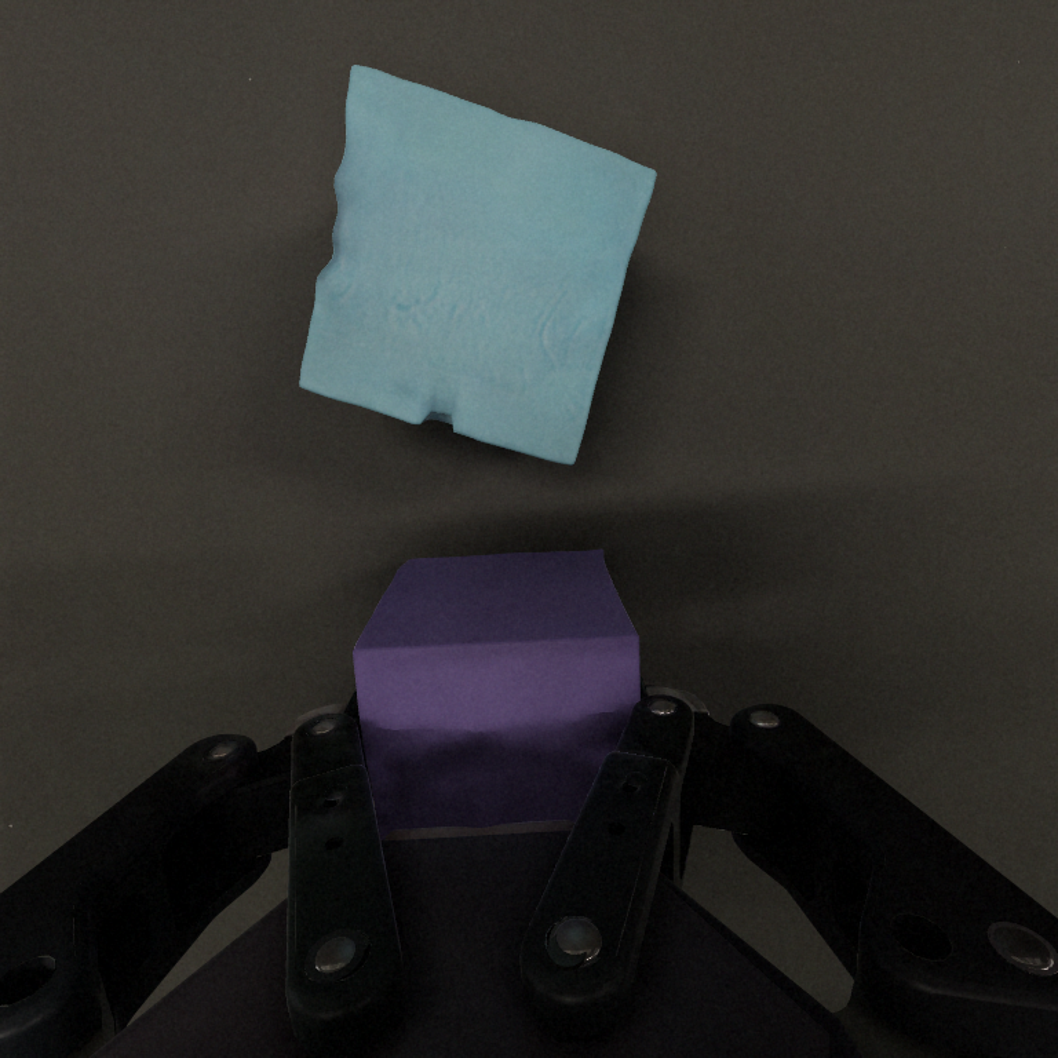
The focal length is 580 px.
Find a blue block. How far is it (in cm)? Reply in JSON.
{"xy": [426, 299], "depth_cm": 11.5}
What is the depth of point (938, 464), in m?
0.182
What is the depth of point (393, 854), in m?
0.085
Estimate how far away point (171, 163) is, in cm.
16.1
